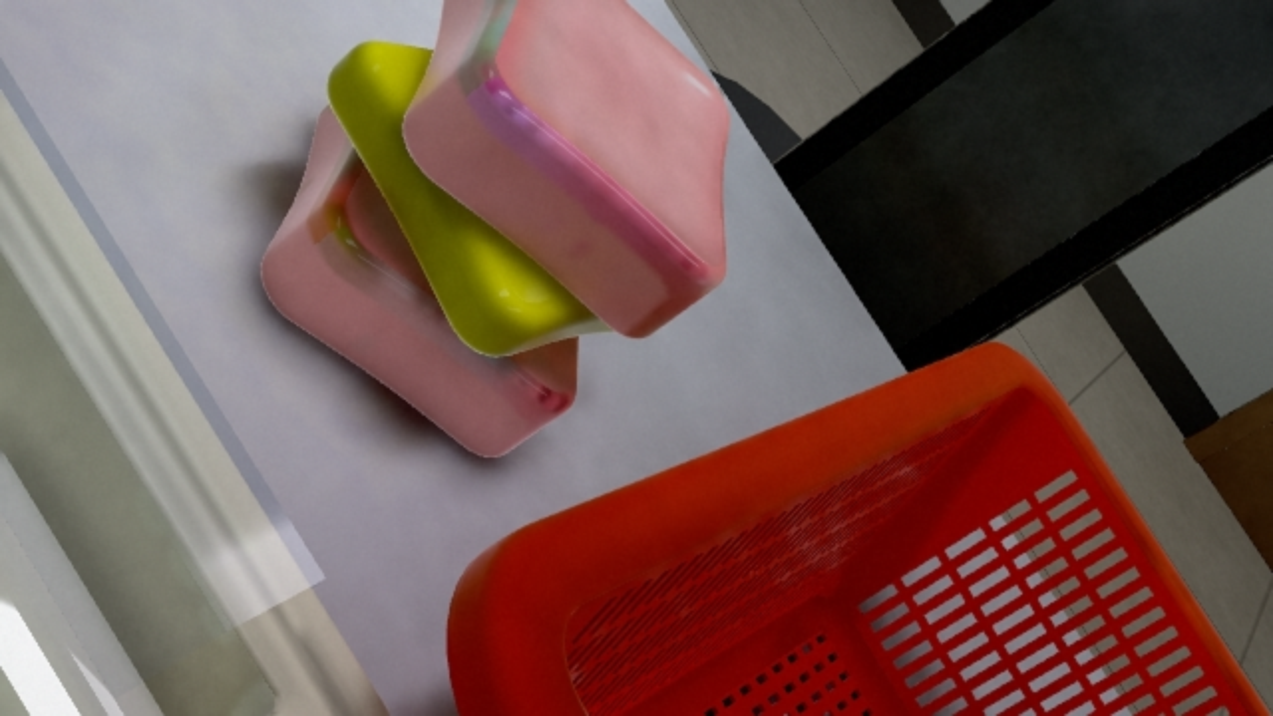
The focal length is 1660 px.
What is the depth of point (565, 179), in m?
0.41
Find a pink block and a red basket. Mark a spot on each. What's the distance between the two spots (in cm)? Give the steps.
Pink block: pixel (577, 110), depth ≈ 41.6 cm
Red basket: pixel (800, 549), depth ≈ 44.5 cm
Offset across the image ≈ 12.8 cm
Depth offset = 44.5 - 41.6 = 2.9 cm
Total distance = sqrt(offset across the image^2 + depth offset^2) = sqrt(12.8^2 + 2.9^2) = 13.1 cm
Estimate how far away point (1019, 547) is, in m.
0.54
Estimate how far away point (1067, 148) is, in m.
0.84
